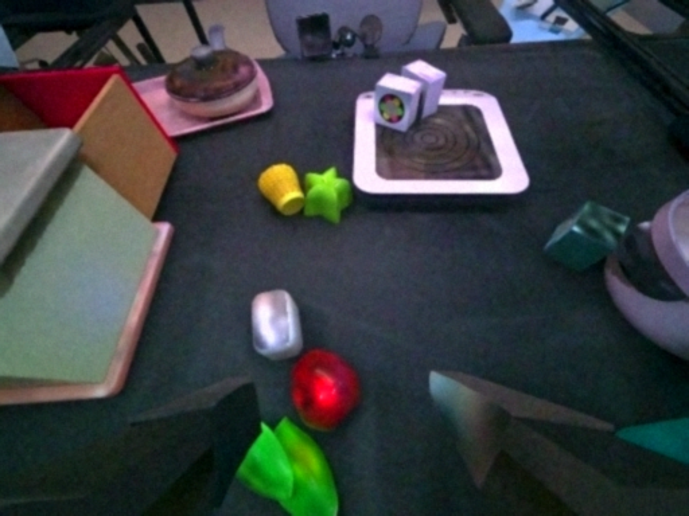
> How much approach distance remains between the fingertips and the green block at (579,230) (mm)? Format: JSON
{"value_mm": 100}
> Distance of the brown lid at (191,73) from the gripper fingertips (mm)? Format: JSON
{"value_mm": 401}
> What direction, left or right, puts the gripper in line with the green block at (579,230)? Format: JSON
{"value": "right"}
> Which direction and how far sideways to align the fingertips with the green toy vegetable at (318,476) (mm)? Format: JSON Use signs: + is left.
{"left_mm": 17}
> Tell me the horizontal and vertical moves to align the end effector with point (373,391). In mm, please. Format: JSON Positive means left and down.
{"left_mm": -19, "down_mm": 47}
> how much do we shift the wrist sideways to center the fingers on point (330,417)
In mm, please. Format: JSON Use signs: + is left.
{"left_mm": 10}
